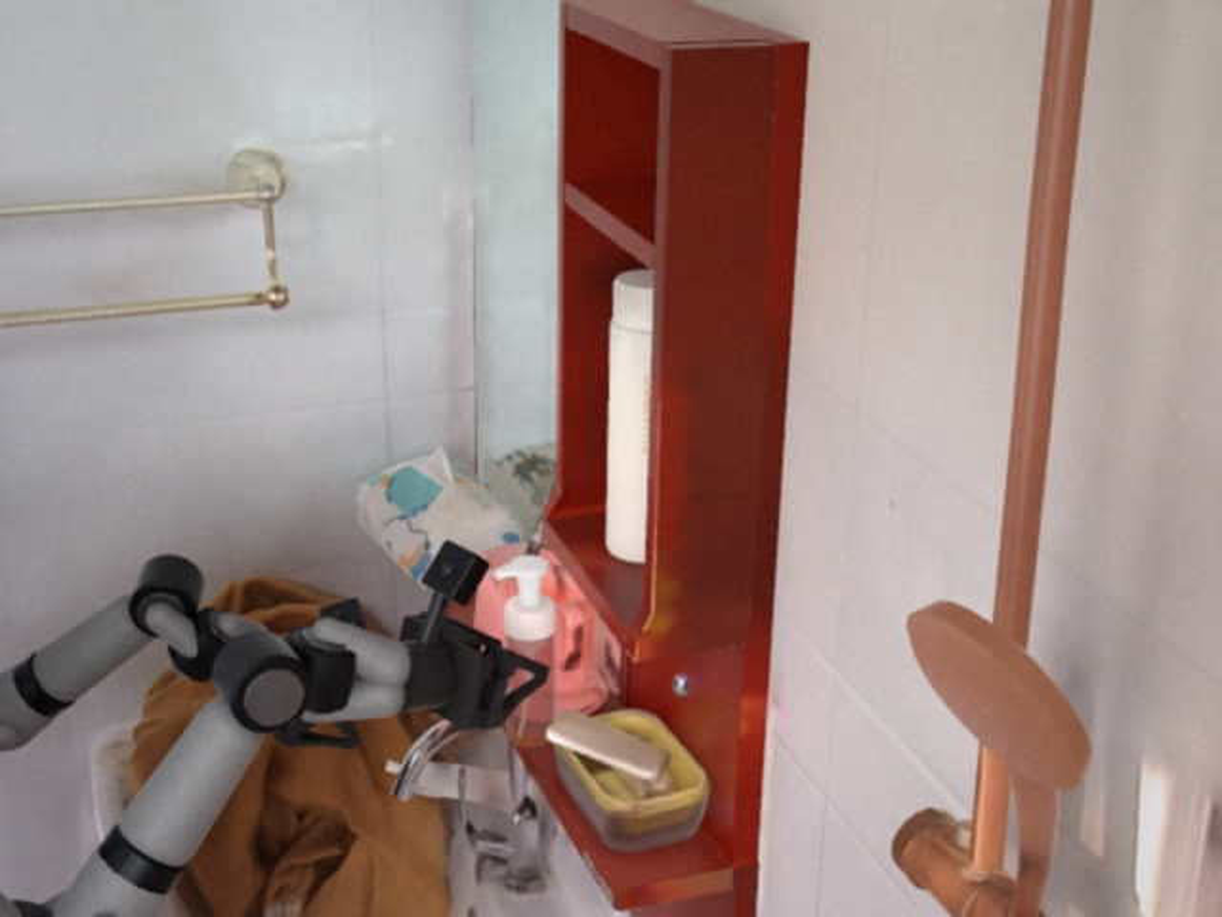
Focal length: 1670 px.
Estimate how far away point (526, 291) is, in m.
1.700
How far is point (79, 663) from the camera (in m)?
1.606
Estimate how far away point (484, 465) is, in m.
1.952
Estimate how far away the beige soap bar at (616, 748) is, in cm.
139.6
